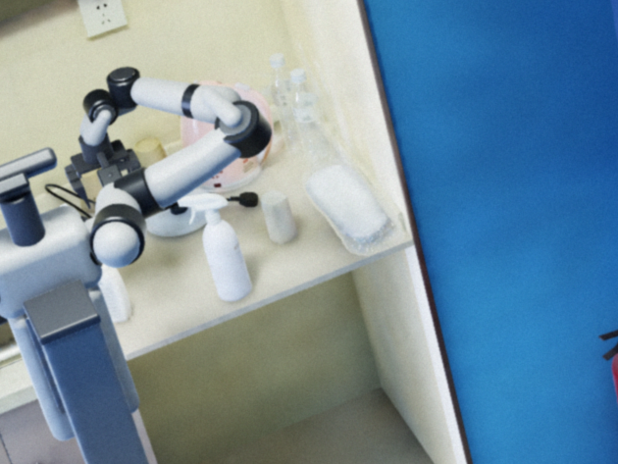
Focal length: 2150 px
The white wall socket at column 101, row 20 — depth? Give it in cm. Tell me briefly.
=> I'd estimate 449 cm.
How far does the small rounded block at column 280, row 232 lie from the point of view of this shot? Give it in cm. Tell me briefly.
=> Roughly 435 cm.
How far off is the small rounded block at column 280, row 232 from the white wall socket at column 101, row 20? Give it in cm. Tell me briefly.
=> Somewhere around 60 cm.
